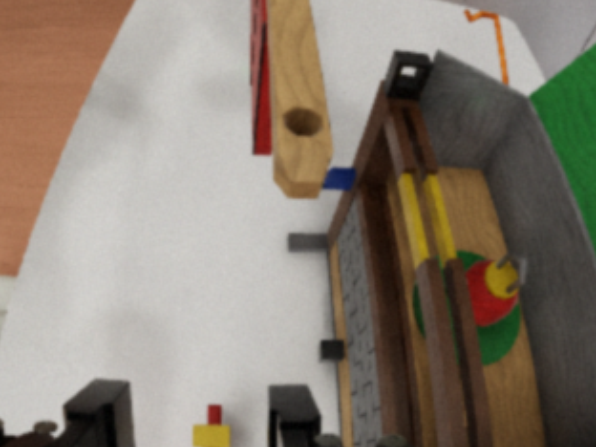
The bar near <304, 94> is at a depth of 0.077 m.
The lantern near <493, 300> is at a depth of 0.210 m.
The surface at <568, 348> is at a depth of 0.205 m.
The surface at <316, 0> is at a depth of 0.590 m.
